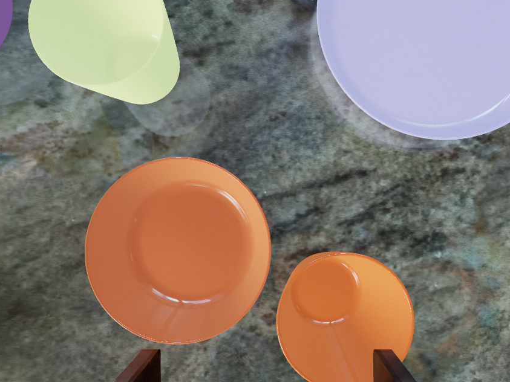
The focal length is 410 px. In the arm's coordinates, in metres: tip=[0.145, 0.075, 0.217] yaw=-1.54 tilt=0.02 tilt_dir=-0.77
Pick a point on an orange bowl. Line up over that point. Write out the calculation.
Orange bowl: at (168, 226)
Spot straight below the gripper: (269, 292)
Error right in the picture ~ -0.075 m
Error up in the picture ~ 0.051 m
Picture right, in the arm's axes = (cos(yaw), sin(yaw)) = (cos(-1.54), sin(-1.54)) = (0.031, -1.000)
Picture up, in the arm's axes = (-sin(yaw), cos(yaw)) = (1.000, 0.031)
Move = error right * picture right + error up * picture up = -0.075 * (0.031, -1.000) + 0.051 * (1.000, 0.031) = (0.049, 0.077) m
Target = tip + move = (0.145, 0.075) + (0.049, 0.077) = (0.194, 0.152) m
Length of the move = sqrt(0.049**2 + 0.077**2) = 0.091 m
Already lined up (within 0.02 m)? 0.091 >= 0.02, so no
